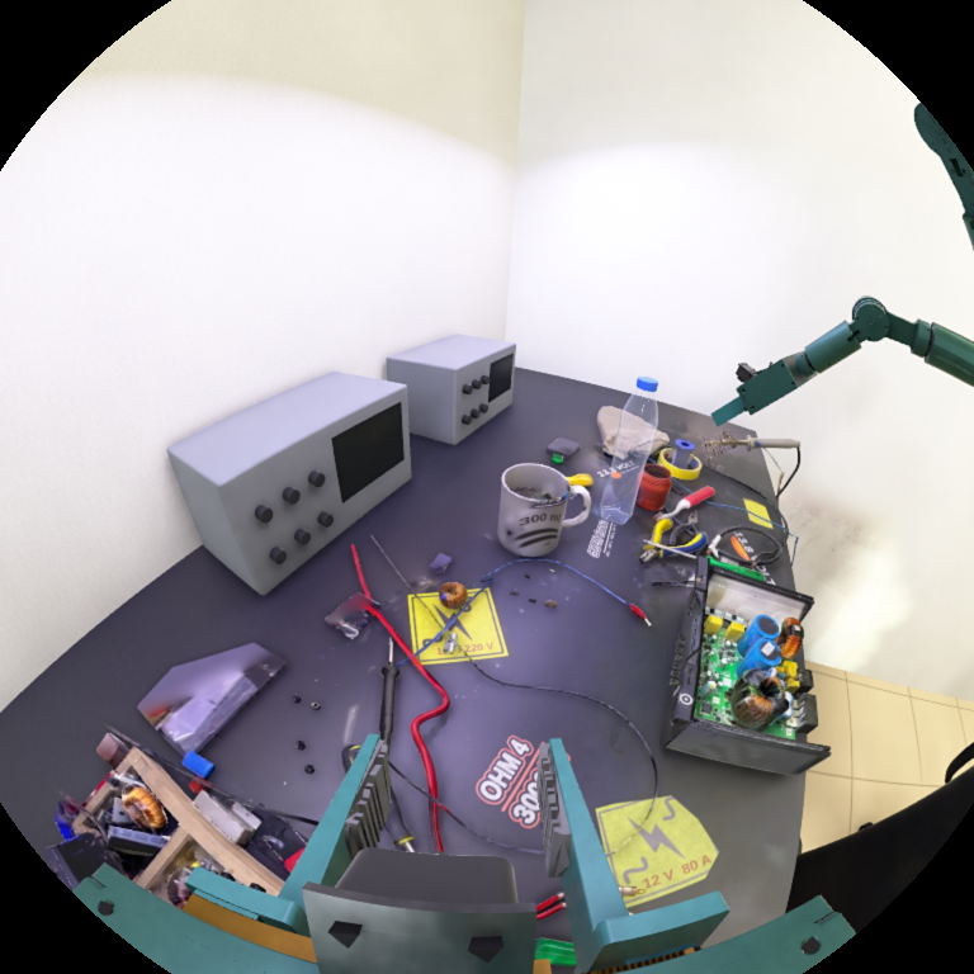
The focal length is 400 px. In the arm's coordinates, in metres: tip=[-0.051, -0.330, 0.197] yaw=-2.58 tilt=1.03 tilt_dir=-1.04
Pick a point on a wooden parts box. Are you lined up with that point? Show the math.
Wooden parts box: pixel (170, 792)
Going straight down, the gripper lands at: (463, 831)
Offset right in the image ≈ -0.228 m
Offset up in the image ≈ -0.029 m (as if seen from straight overhead; perspective puts the point's pixel above the landing spot)
Image right, in the arm's axes = (cos(yaw), sin(yaw)) = (cos(-2.58), sin(-2.58)) = (-0.846, -0.533)
Image up, in the arm's axes = (-sin(yaw), cos(yaw)) = (0.533, -0.846)
Move = offset right * image right + offset up * image up = -0.228 * (-0.846, -0.533) + (-0.029) * (0.533, -0.846) = (0.177, 0.146) m
Target = tip + move = (-0.051, -0.330) + (0.177, 0.146) = (0.126, -0.184) m
Length of the move = sqrt(0.177^2 + 0.146^2) = 0.229 m
Lined up (within 0.02 m)? 0.229 >= 0.02, so no
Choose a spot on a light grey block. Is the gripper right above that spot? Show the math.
Light grey block: pixel (232, 814)
Going straight down, the gripper lands at: (463, 831)
Offset right in the image ≈ -0.190 m
Offset up in the image ≈ -0.024 m (as if seen from straight overhead; perspective puts the point's pixel above the landing spot)
Image right, in the arm's axes = (cos(yaw), sin(yaw)) = (cos(-2.58), sin(-2.58)) = (-0.846, -0.533)
Image up, in the arm's axes = (-sin(yaw), cos(yaw)) = (0.533, -0.846)
Move = offset right * image right + offset up * image up = -0.190 * (-0.846, -0.533) + (-0.024) * (0.533, -0.846) = (0.148, 0.122) m
Target = tip + move = (-0.051, -0.330) + (0.148, 0.122) = (0.097, -0.208) m
Length of the move = sqrt(0.148^2 + 0.122^2) = 0.192 m
Lined up (within 0.02 m)? 0.192 >= 0.02, so no
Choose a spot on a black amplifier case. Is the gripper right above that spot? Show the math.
Black amplifier case: pixel (738, 704)
Going straight down, the gripper lands at: (463, 831)
Offset right in the image ≈ 0.250 m
Offset up in the image ≈ 0.082 m
Image right, in the arm's axes = (cos(yaw), sin(yaw)) = (cos(-2.58), sin(-2.58)) = (-0.846, -0.533)
Image up, in the arm's axes = (-sin(yaw), cos(yaw)) = (0.533, -0.846)
Move = offset right * image right + offset up * image up = 0.250 * (-0.846, -0.533) + 0.082 * (0.533, -0.846) = (-0.168, -0.203) m
Target = tip + move = (-0.051, -0.330) + (-0.168, -0.203) = (-0.219, -0.533) m
Length of the move = sqrt((-0.168)^2 + (-0.203)^2) = 0.264 m
Lined up (within 0.02 m)? 0.264 >= 0.02, so no
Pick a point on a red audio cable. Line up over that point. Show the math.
Red audio cable: pixel (416, 734)
Going straight down, the gripper lands at: (463, 831)
Offset right in the image ≈ -0.039 m
Offset up in the image ≈ 0.074 m
Image right, in the arm's axes = (cos(yaw), sin(yaw)) = (cos(-2.58), sin(-2.58)) = (-0.846, -0.533)
Image up, in the arm's axes = (-sin(yaw), cos(yaw)) = (0.533, -0.846)
Move = offset right * image right + offset up * image up = -0.039 * (-0.846, -0.533) + 0.074 * (0.533, -0.846) = (0.072, -0.042) m
Target = tip + move = (-0.051, -0.330) + (0.072, -0.042) = (0.021, -0.372) m
Length of the move = sqrt(0.072^2 + (-0.042)^2) = 0.083 m
Lined up to begin with (within 0.02 m)? 0.083 >= 0.02, so no
